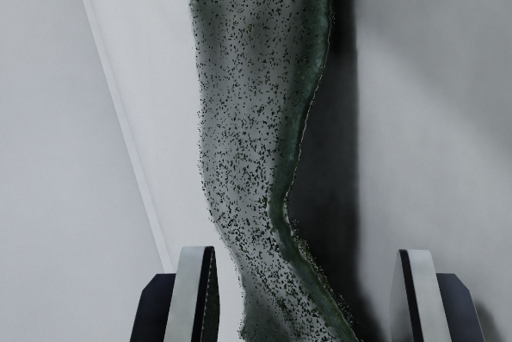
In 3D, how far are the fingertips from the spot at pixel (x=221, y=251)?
That's about 18.9 centimeters.
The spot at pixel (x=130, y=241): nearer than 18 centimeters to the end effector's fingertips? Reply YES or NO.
NO
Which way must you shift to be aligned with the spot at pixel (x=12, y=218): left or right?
My answer: left.
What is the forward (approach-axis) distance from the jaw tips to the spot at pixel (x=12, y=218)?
The spot at pixel (x=12, y=218) is 23.1 centimeters ahead.
